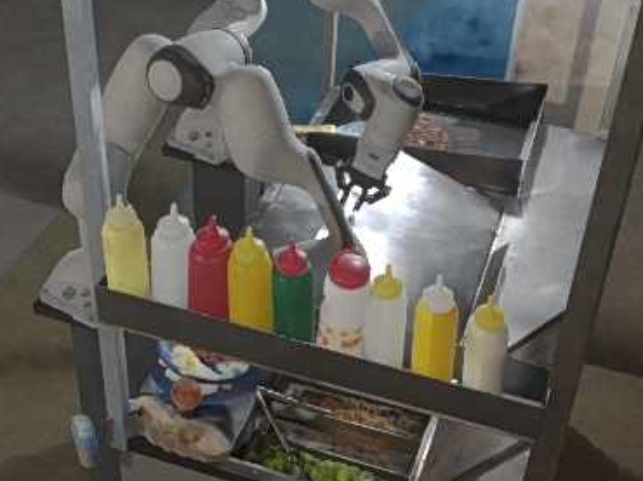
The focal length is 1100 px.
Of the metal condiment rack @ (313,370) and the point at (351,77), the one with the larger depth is the point at (351,77).
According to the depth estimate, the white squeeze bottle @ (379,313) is 1.56 metres from the camera.
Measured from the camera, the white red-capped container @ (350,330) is 1.60 metres away.
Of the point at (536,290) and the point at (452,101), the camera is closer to the point at (536,290).
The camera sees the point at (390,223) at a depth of 2.42 metres.
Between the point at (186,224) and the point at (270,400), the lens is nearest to the point at (186,224).
